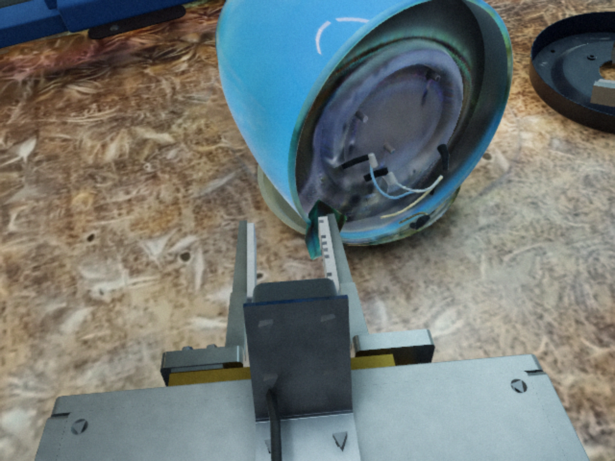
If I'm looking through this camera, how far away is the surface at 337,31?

The depth is 24.1 centimeters.

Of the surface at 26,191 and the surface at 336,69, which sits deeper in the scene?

I'd go with the surface at 26,191.

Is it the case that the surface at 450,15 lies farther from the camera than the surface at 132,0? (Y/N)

N.

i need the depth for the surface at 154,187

Estimated at 41.3 centimeters.

